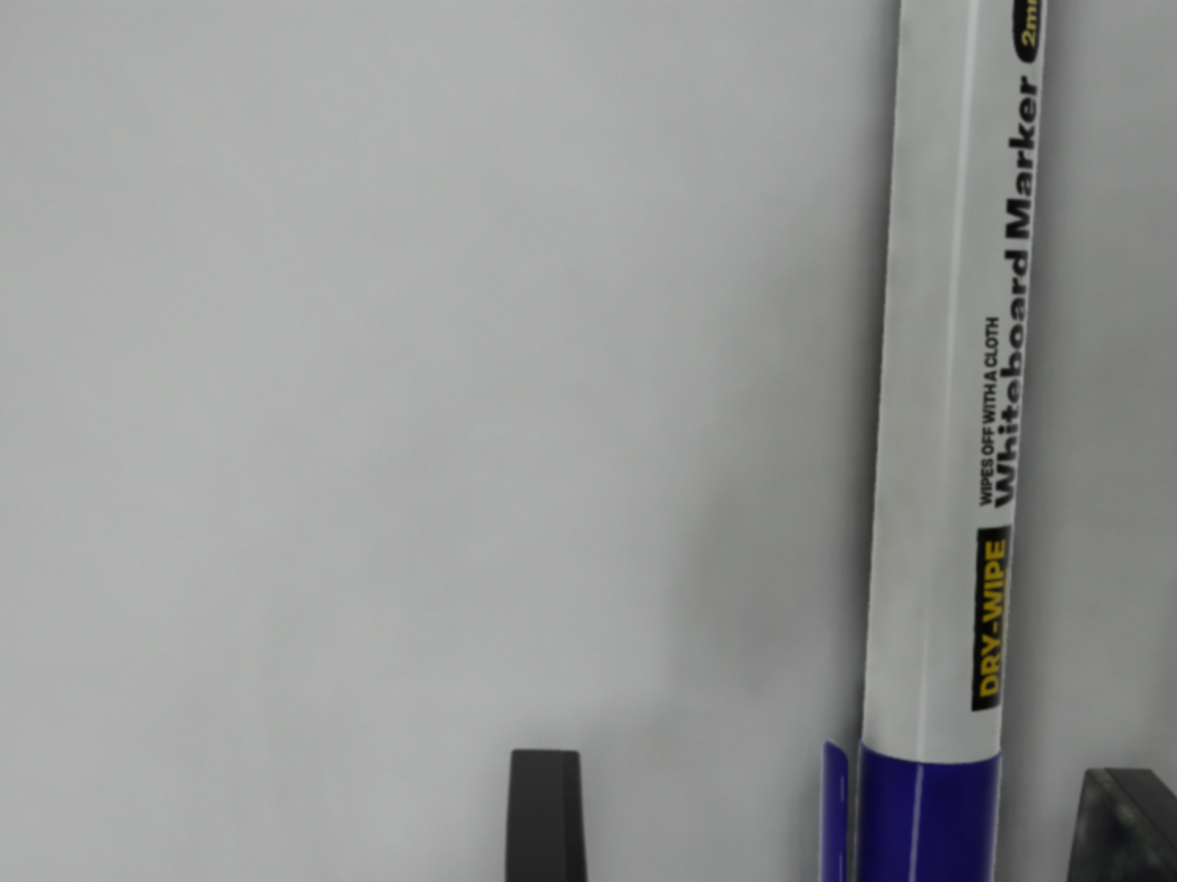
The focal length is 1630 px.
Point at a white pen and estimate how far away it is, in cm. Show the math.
Location: (974, 431)
Edges: (882, 374), (1023, 381)
Span in pixels = √((1023 - 882)² + (381 - 374)²) = 141 px
True span ≈ 1.5 cm
Depth = focal length · true span / span in pixels = 1630 · 1.5 / 141 = 17.3 cm
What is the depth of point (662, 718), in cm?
19.2
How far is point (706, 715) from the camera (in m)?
0.192
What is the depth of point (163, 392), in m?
0.185
